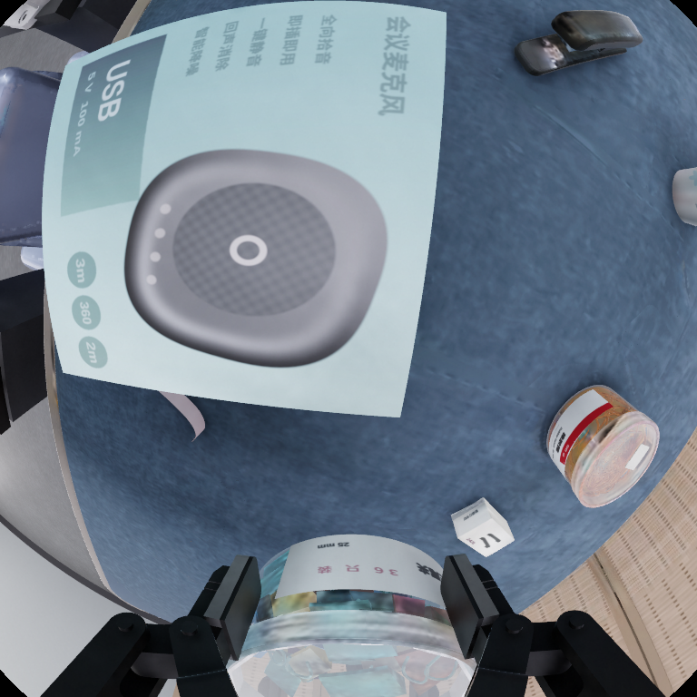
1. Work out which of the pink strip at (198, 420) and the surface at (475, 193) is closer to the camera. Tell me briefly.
The surface at (475, 193), by the look of it.
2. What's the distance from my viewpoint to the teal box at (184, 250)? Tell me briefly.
Close to 0.106 metres.
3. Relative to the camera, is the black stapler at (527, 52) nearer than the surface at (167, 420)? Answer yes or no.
yes
